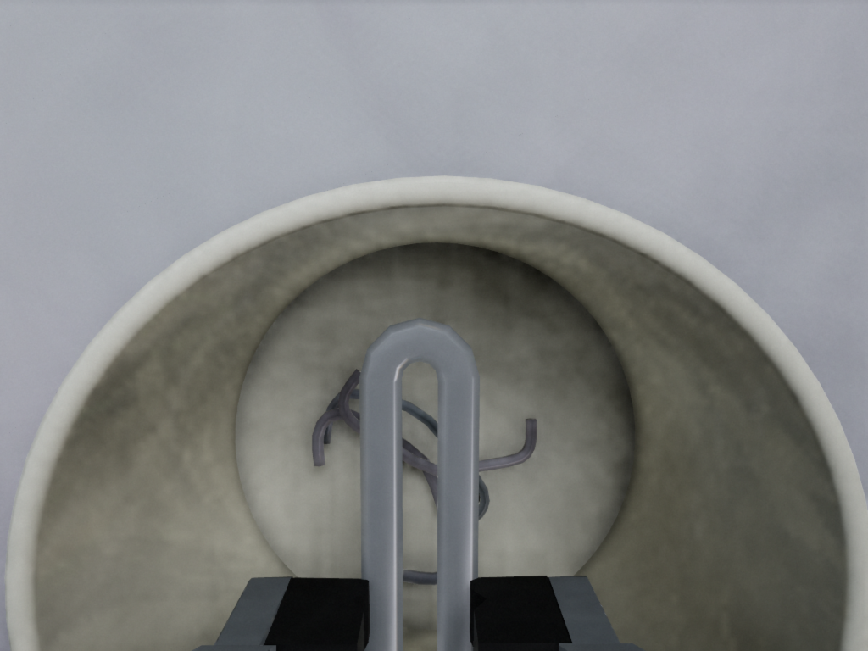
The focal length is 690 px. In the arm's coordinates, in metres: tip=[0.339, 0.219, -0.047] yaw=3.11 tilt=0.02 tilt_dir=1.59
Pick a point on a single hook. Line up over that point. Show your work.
Single hook: at (319, 448)
Spot straight below the gripper: (423, 482)
Error right in the image ≈ -0.020 m
Error up in the image ≈ 0.008 m
Image right, in the arm's axes = (cos(yaw), sin(yaw)) = (cos(3.11), sin(3.11)) = (-1.000, 0.032)
Image up, in the arm's axes = (-sin(yaw), cos(yaw)) = (-0.032, -1.000)
Move = error right × image right + error up × image up = -0.020 × (-1.000, 0.032) + 0.008 × (-0.032, -1.000) = (0.020, -0.009) m
Target = tip + move = (0.339, 0.219) + (0.020, -0.009) = (0.359, 0.210) m
Distance to move = √(0.020² + (-0.009)²) = 0.022 m
Lined up to begin with (within 0.02 m)? 0.022 ≥ 0.02, so no
